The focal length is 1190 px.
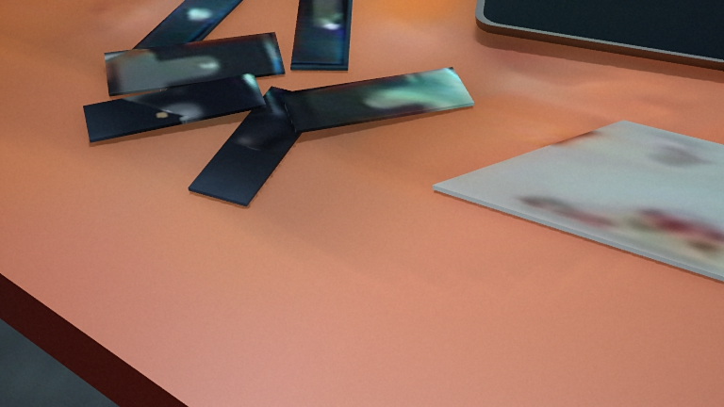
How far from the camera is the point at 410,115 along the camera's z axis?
0.41 meters

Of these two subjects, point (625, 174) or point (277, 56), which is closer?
point (625, 174)

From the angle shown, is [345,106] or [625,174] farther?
[345,106]

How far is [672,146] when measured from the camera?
0.40 meters

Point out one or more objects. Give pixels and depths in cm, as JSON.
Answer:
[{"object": "black rectangular slab", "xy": [326, 101], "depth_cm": 41.4}, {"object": "light grey paper", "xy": [656, 170], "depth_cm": 38.7}, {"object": "dark rectangular slab", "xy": [321, 19], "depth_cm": 45.8}]

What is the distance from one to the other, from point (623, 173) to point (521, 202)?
3.7cm

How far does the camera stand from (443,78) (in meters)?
0.43

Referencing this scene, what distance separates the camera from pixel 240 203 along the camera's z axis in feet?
1.24

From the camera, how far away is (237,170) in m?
0.39

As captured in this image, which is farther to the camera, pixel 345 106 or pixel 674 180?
pixel 345 106

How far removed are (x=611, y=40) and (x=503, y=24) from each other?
0.130 ft

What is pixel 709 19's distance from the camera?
441 millimetres

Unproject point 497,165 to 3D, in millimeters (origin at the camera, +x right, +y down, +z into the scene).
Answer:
(44, -12, 389)

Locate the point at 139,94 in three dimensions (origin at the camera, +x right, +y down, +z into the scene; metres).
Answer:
(-0.078, -0.038, 0.420)

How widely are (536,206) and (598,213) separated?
0.02 m

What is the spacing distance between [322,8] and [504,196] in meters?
0.13

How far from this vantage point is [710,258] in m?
0.35

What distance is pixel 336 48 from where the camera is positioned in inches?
17.43
